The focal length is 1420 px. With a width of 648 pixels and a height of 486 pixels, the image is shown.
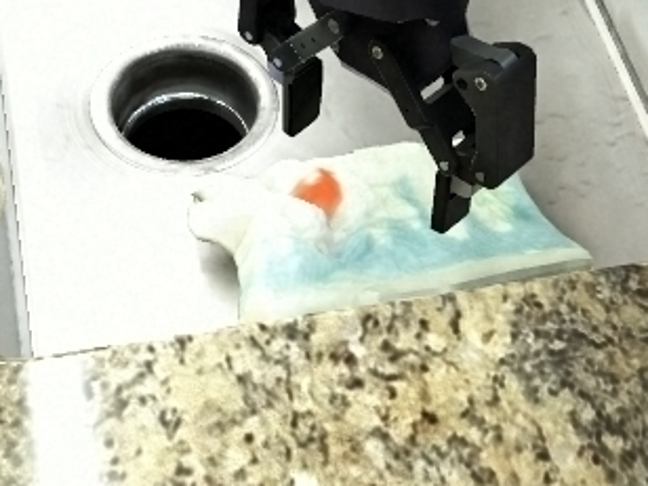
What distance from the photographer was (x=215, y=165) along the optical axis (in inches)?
32.59

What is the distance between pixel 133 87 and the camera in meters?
0.883

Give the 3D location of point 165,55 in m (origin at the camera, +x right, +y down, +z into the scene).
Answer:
(-0.099, -0.116, 0.881)

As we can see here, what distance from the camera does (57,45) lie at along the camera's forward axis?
872 millimetres

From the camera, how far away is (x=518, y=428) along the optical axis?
549 millimetres

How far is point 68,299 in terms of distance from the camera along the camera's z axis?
76.0 cm

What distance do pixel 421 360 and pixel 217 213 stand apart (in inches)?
8.43

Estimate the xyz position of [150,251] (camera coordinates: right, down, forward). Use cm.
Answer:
(-9.6, 0.5, 78.7)

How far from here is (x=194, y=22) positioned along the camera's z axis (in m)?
0.895

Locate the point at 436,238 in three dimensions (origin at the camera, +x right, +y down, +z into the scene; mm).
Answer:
(60, -2, 761)

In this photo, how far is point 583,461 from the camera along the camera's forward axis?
0.542 meters

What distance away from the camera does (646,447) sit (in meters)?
0.547

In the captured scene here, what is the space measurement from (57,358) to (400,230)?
25.5 centimetres

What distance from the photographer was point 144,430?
0.539m

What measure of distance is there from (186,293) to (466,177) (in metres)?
0.218

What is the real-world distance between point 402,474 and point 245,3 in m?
0.234

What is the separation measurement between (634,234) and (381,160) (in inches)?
5.95

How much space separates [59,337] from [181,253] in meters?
0.085
